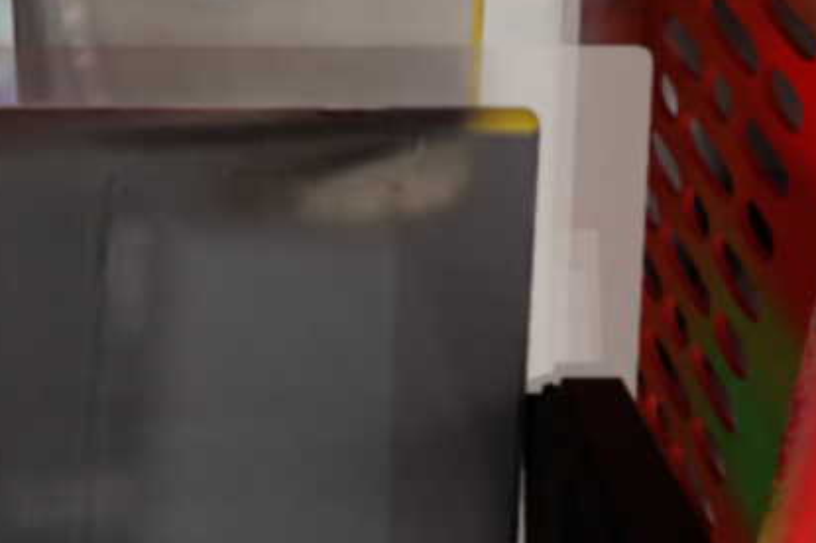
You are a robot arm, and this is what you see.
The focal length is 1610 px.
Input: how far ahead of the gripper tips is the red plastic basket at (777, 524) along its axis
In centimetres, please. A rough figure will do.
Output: 3 cm
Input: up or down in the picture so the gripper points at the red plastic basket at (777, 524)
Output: Down
